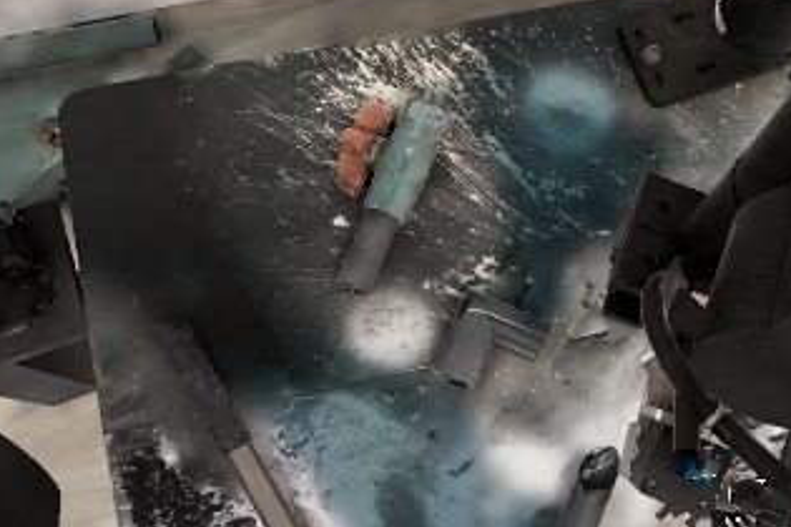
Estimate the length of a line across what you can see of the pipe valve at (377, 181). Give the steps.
Actual size ~ 5.6 cm
Edges: (339, 163), (414, 200)
Size in pixels = sqrt((414 - 339)**2 + (200 - 163)**2) = 84 px
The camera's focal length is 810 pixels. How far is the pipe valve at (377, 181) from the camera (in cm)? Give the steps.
Distance from the camera = focal length * actual size / size in pixels = 810 * 5.6 / 84 = 54.0 cm
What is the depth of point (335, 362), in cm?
52.0
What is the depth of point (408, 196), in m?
0.52
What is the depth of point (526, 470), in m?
0.51
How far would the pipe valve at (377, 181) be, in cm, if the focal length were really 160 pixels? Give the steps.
Distance from the camera = focal length * actual size / size in pixels = 160 * 5.6 / 84 = 10.7 cm
